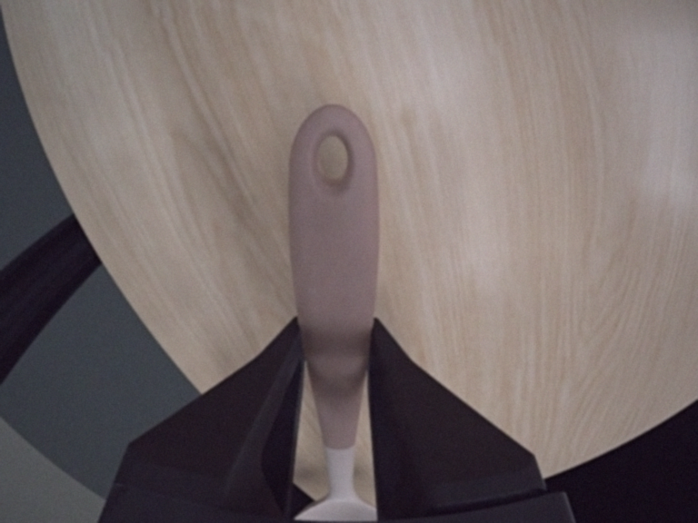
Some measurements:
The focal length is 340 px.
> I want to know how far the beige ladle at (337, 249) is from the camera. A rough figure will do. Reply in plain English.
It's 8 centimetres away.
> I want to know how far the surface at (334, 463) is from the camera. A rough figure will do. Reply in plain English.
It's 14 centimetres away.
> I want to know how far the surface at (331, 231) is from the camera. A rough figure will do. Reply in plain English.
It's 8 centimetres away.
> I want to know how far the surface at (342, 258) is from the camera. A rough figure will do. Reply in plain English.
It's 8 centimetres away.
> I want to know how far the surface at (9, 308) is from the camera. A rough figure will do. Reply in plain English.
It's 27 centimetres away.
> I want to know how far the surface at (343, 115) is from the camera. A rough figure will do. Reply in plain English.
It's 7 centimetres away.
